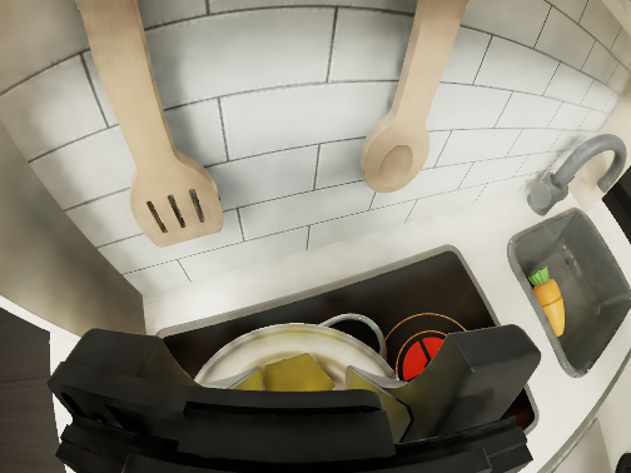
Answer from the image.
Work out how much farther pixel (189,88) lies from the camera than the wooden slotted spatula near (132,88) does. Answer in a sentence.
Answer:
Depth difference is 3.0 centimetres.
In three-dimensional space, how far apart are the wooden slotted spatula near (132,88) and the tap spout near (611,173)? Answer in a sentence.
Answer:
It's about 49.0 centimetres.
Work out how far pixel (352,228) is from the camera's viewpoint. Tell me briefly.
Answer:
Approximately 24.1 centimetres.
